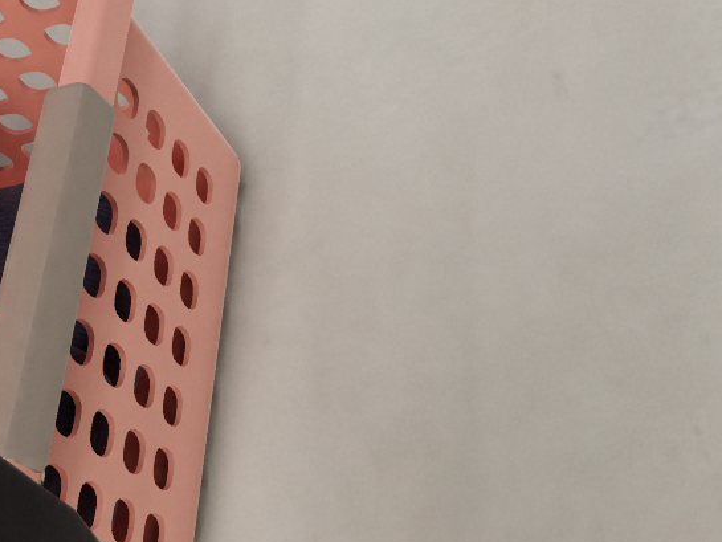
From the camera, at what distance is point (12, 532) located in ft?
0.188

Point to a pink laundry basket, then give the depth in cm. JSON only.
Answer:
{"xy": [90, 134], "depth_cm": 27.4}

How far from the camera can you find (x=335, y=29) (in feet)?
1.252

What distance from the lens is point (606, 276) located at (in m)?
0.298

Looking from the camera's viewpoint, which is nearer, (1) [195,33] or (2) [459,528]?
(2) [459,528]

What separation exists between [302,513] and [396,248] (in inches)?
3.06

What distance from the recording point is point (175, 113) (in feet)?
1.082

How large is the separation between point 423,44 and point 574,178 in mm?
76

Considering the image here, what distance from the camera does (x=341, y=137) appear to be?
35.9 centimetres

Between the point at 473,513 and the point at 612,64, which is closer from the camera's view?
the point at 473,513

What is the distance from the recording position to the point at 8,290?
9.96 inches

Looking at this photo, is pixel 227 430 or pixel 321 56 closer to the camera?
pixel 227 430

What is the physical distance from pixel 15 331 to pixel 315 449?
0.311ft

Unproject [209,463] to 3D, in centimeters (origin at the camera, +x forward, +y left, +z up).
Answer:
(32.5, 4.1, -5.2)

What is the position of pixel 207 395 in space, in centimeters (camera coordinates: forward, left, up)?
(32.6, 4.2, -3.4)

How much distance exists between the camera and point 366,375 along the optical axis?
316 mm

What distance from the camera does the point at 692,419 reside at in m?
0.271

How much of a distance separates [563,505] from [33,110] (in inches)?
7.83
